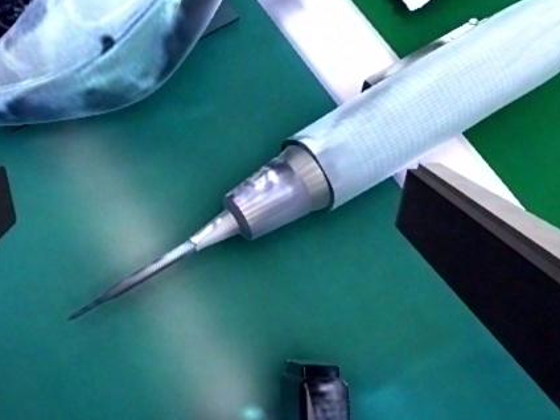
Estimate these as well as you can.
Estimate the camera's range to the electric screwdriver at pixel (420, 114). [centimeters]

The electric screwdriver at pixel (420, 114) sits about 17.7 cm away.

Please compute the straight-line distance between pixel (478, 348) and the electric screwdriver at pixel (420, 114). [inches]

About 4.1 in apart.

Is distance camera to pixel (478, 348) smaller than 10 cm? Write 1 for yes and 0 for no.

0

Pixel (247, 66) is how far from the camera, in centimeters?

Approximately 20.6 cm.

